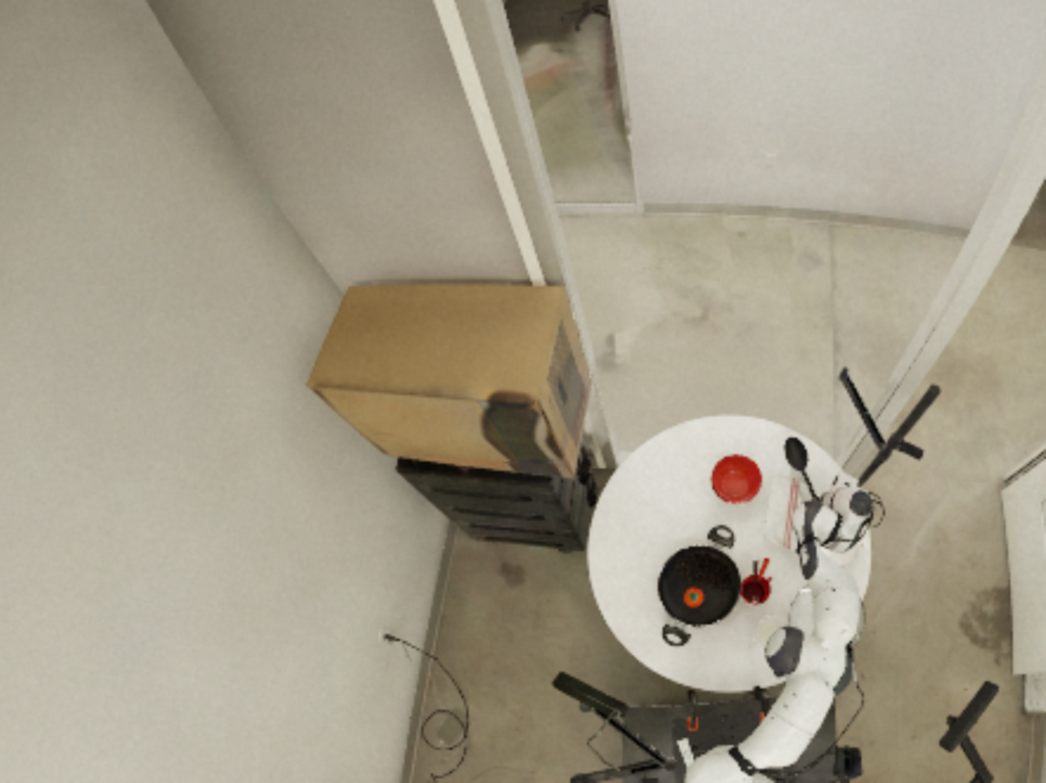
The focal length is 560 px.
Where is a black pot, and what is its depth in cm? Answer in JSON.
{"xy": [718, 599], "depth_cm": 158.8}
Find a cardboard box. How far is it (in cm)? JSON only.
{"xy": [531, 405], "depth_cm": 120.0}
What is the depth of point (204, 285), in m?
1.042
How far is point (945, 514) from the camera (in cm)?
226.3
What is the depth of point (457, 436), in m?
1.448
